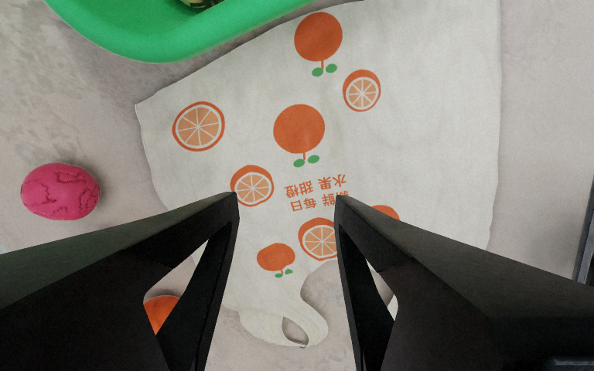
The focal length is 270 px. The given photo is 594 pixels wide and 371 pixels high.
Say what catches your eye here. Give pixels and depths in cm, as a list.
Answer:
- pink fake fruit (78, 190): 26.9 cm

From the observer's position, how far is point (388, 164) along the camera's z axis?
0.810ft

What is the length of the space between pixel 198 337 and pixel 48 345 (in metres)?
0.046

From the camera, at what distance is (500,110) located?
0.782 feet

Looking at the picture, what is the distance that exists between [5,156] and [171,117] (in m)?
0.214

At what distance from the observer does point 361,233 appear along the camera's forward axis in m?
0.066

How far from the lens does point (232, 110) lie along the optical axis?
9.66 inches

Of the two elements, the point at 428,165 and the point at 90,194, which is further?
the point at 90,194

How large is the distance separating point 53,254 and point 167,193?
0.874ft

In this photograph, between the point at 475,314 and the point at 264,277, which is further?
the point at 264,277

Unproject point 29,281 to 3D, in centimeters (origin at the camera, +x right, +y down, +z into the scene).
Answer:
(-3.0, 1.1, 3.0)

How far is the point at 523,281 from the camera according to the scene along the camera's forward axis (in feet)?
0.111

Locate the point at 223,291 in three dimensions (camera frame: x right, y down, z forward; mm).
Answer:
(-23, 33, 84)

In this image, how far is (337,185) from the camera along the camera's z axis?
10.08 inches

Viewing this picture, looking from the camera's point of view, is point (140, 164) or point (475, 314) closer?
point (475, 314)

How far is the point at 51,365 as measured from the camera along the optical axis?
0.095ft

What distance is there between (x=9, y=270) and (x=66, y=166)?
0.317 meters

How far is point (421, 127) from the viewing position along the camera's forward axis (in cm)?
23.5
